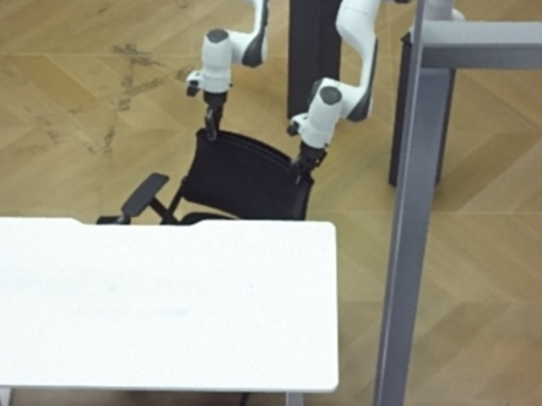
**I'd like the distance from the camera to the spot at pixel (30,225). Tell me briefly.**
The spot at pixel (30,225) sits about 4.35 metres away.

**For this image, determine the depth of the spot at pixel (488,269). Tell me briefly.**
The spot at pixel (488,269) sits about 5.16 metres away.

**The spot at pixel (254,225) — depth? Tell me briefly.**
Somewhere near 4.35 metres.

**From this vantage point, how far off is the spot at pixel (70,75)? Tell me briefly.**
Roughly 5.76 metres from the viewpoint.

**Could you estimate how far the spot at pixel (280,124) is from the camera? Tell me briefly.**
Depth: 5.60 metres.

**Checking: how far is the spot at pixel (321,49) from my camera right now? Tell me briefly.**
I'd estimate 5.22 metres.

